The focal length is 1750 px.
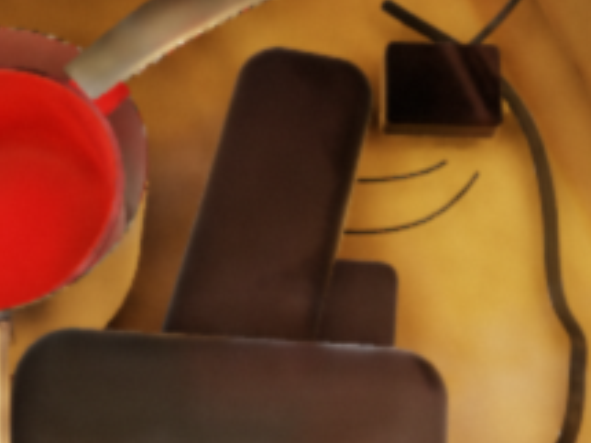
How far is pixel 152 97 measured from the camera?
0.523m

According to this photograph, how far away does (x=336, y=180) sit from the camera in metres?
0.473

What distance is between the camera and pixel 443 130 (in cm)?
51.1

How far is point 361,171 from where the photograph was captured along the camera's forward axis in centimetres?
51.4

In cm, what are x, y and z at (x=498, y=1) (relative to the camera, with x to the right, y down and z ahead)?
(6.4, -6.9, 54.9)

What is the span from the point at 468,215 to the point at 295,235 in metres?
0.069

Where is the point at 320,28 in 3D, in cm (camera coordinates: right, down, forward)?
(0.8, -5.9, 54.0)

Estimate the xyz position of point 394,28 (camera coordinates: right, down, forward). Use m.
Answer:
(0.031, -0.060, 0.541)

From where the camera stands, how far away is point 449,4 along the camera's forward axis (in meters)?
0.547

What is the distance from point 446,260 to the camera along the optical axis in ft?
1.640

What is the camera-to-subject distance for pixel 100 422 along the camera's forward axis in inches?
16.48

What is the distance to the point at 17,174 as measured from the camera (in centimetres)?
49.4

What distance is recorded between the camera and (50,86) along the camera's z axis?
470 mm
